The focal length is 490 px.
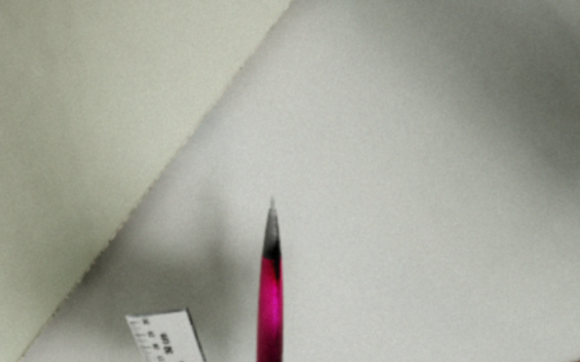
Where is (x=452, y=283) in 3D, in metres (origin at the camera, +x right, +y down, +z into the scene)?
(0.087, 0.056, 0.268)

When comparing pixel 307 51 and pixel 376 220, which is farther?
pixel 376 220

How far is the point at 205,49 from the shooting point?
0.591 feet

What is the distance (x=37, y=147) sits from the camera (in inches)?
7.52

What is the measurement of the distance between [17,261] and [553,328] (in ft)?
0.96

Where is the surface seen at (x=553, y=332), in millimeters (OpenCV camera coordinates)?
(153, 89, 293)

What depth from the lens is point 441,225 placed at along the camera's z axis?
0.25 metres

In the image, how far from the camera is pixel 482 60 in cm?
24.5

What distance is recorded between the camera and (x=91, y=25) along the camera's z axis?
17.2cm

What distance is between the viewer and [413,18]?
22.4 cm

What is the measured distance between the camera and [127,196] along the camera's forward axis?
206mm

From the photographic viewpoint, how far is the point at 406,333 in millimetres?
283

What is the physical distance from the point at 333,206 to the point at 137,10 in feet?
0.41

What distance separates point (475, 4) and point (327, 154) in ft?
0.36

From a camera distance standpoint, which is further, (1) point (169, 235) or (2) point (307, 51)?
(1) point (169, 235)

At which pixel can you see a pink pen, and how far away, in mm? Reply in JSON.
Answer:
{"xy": [274, 310], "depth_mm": 159}

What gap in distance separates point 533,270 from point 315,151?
14.2 cm
